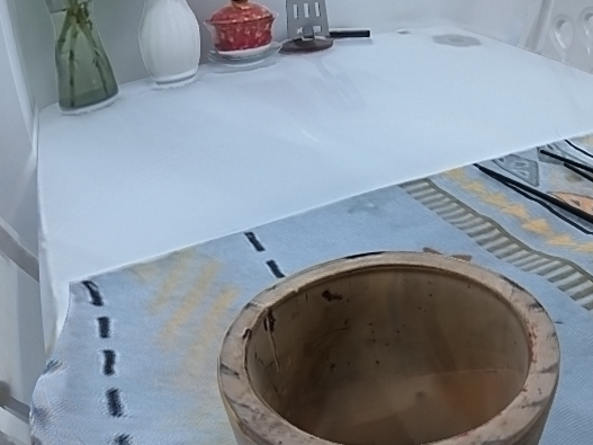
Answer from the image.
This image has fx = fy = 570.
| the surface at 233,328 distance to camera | 16.9 cm |
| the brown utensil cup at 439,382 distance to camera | 20.3 cm |
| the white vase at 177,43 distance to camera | 78.8 cm |
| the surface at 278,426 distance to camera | 13.3 cm |
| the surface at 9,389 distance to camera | 41.3 cm |
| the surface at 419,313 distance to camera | 19.0 cm |
